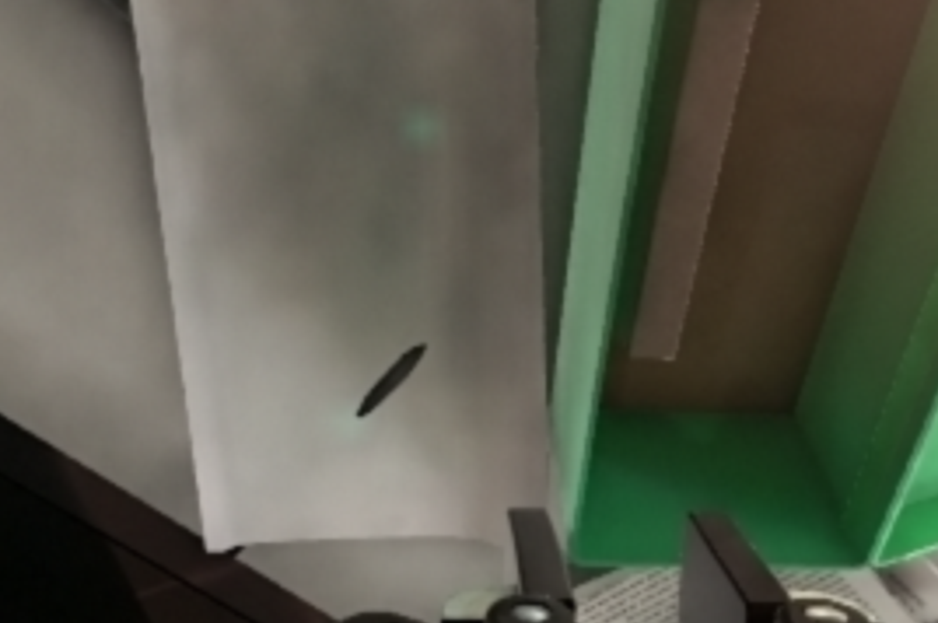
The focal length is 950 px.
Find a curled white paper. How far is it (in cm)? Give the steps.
Position in the image: (299, 267)
Opposite edges: (165, 252), (542, 229)
Size in pixels = √((542 − 165)² + (252 − 229)²) = 378 px
Actual size ≈ 9.0 cm
Depth = focal length × actual size / size in pixels = 950 × 9.0 / 378 = 22.6 cm
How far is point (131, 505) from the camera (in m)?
0.252
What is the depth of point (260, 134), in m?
0.221
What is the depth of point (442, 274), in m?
0.243
